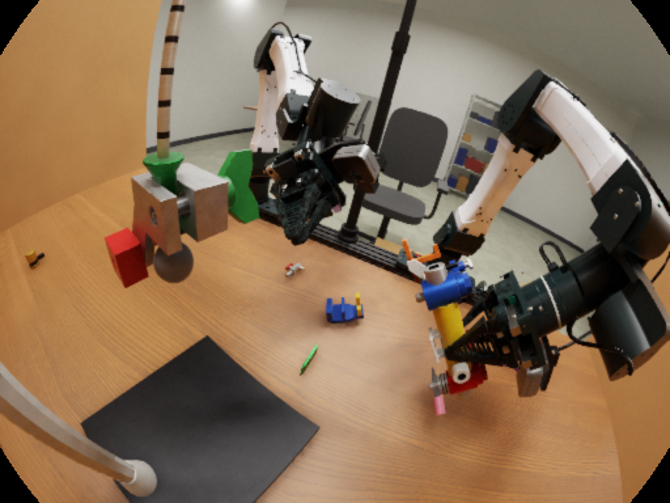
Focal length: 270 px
Of the pair the wing screw seen at (237, 167) and the point at (424, 132), the one farther out is the point at (424, 132).
The clamp seen at (206, 189) lies at a distance from the wing screw seen at (237, 167) of about 1.2 inches.
Relative to the clamp seen at (206, 189), the stand seen at (165, 425) is further back by 4.4 inches.
The vector from the stand seen at (165, 425) to the point at (537, 308) has a length of 15.9 inches.
Measured point to point, the point at (531, 476) and the cylinder seen at (442, 288) are 14.2 inches apart.
Measured from the camera, the farther of the point at (338, 250) and the point at (531, 476) is the point at (338, 250).
From where the picture was taken, the cylinder seen at (442, 288) is about 9.3 inches away.
